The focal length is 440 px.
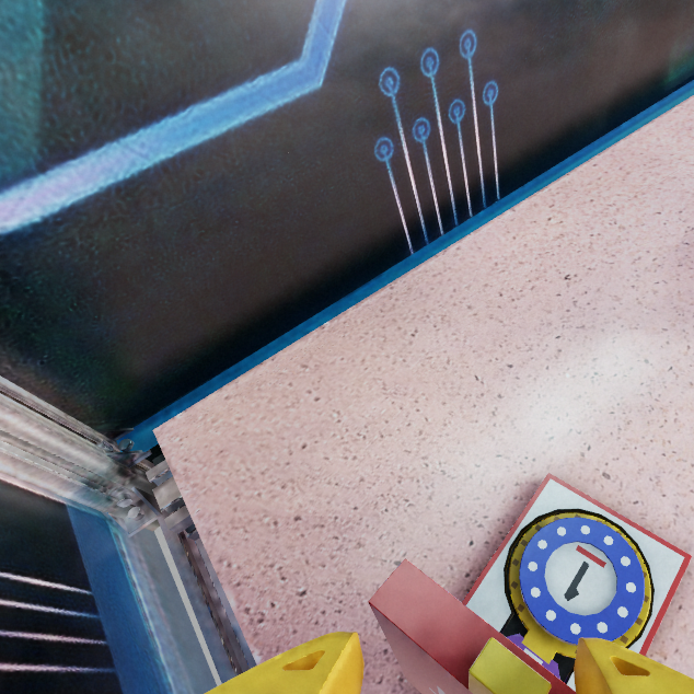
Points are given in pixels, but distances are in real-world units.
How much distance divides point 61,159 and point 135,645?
28.8 centimetres

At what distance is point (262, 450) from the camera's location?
0.332 metres

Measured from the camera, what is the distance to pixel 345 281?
0.422 metres

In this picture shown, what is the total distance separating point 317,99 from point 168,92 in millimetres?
88

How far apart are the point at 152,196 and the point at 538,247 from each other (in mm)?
283

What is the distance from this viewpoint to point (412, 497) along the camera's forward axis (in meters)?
0.265

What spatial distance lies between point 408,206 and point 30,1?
0.240 meters

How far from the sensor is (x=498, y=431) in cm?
27.1

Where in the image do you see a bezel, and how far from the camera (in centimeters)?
(530, 582), 18.5 centimeters

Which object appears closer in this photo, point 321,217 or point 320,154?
point 320,154

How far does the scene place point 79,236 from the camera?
0.326 meters

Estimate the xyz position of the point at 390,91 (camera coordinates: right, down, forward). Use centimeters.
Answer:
(4.8, -18.0, 35.1)

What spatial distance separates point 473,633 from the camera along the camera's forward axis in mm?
102

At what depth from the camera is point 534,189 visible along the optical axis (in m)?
0.441

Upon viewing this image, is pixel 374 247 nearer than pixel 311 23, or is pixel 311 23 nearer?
pixel 311 23

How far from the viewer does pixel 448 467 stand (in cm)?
26.8

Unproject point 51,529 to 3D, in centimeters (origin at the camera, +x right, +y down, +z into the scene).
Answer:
(-17.4, 12.6, 33.9)

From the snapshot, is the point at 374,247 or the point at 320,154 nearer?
the point at 320,154
